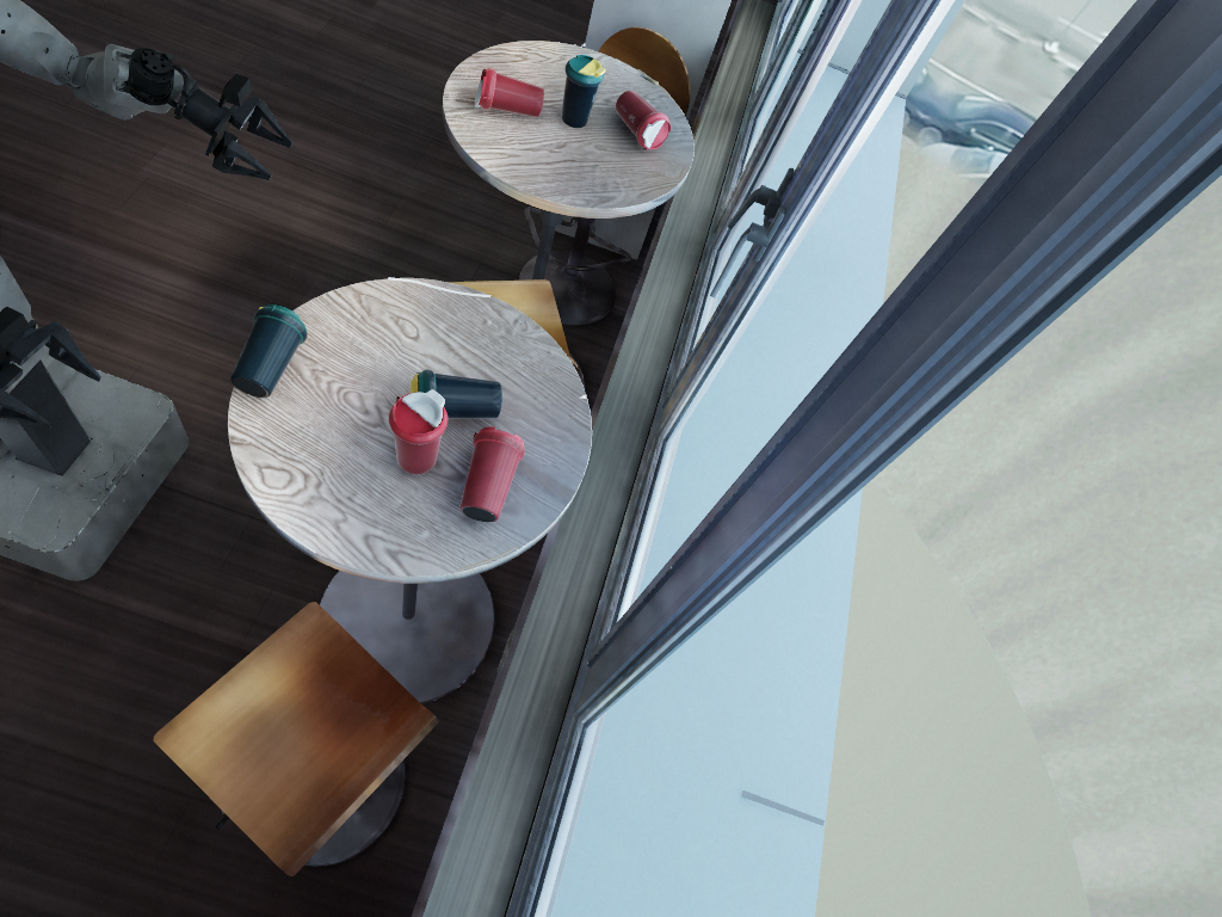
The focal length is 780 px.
(1) Which has the larger depth value, the red cup near (x=487, y=457) or the stool near (x=345, y=737)?
Solution: the stool
(2) Estimate, in the real 3D scene, the distance from the stool near (x=345, y=737) to the red cup near (x=487, y=457). I need it in feet. No need to be exact.
Solution: 2 feet
(3) Please report the distance between the lens and the dark blue cup near (x=275, y=340). I need it in feet. No need to be exact.
Solution: 4 feet
